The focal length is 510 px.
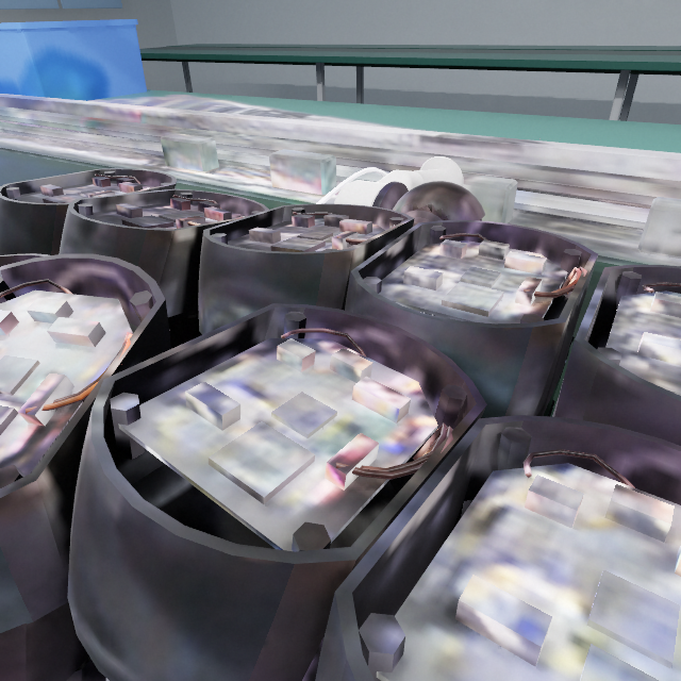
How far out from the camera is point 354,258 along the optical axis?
16.4 centimetres

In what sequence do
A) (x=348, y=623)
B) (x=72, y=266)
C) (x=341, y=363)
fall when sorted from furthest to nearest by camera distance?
(x=72, y=266)
(x=341, y=363)
(x=348, y=623)

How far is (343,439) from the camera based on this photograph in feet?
0.34

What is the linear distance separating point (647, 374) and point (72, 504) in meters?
0.13

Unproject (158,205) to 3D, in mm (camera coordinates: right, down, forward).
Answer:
(-85, -63, 237)

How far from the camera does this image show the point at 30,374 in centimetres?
12.1

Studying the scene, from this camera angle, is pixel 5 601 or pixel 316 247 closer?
pixel 5 601

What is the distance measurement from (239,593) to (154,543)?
0.049ft

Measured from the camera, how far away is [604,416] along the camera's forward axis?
0.367 ft

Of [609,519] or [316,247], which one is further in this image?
[316,247]

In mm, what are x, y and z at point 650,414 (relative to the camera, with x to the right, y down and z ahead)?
(64, 15, 105)

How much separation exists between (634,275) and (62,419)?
0.529 ft

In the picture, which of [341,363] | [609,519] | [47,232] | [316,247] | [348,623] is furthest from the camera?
[47,232]

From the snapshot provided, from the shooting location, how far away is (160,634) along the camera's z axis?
0.260 ft

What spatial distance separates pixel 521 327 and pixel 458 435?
41 mm

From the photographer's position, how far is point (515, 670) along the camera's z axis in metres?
0.06

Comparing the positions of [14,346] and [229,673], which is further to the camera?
[14,346]

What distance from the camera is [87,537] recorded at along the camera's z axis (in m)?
0.09

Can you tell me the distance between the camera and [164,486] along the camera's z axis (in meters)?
0.12

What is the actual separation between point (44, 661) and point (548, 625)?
0.11m

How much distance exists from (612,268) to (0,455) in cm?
16.9

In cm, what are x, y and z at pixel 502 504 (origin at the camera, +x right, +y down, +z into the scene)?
(2.9, 2.9, 9.0)

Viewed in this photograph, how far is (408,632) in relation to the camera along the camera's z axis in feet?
0.23
